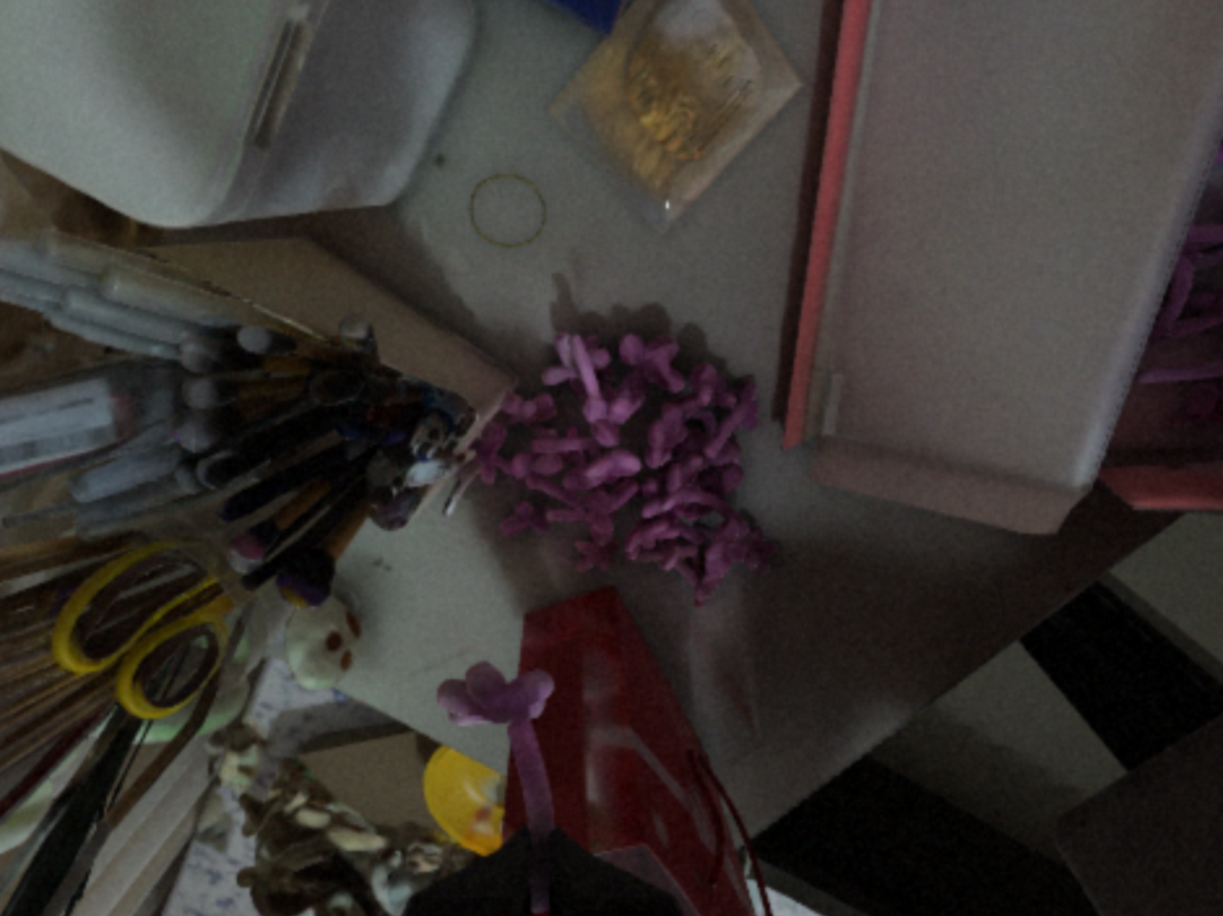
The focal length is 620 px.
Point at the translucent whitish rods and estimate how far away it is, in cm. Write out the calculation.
Pixel: (152, 300)
Edges: (104, 345), (132, 252)
Span in pixels = √((132 - 104)² + (345 - 252)²) = 97 px
Physical span ≈ 3.5 cm
Distance from the camera = focal length · physical span / span in pixels = 620 · 3.5 / 97 = 22.4 cm
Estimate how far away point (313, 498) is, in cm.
30.4
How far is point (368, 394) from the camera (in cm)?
27.2
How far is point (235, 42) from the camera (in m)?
0.18
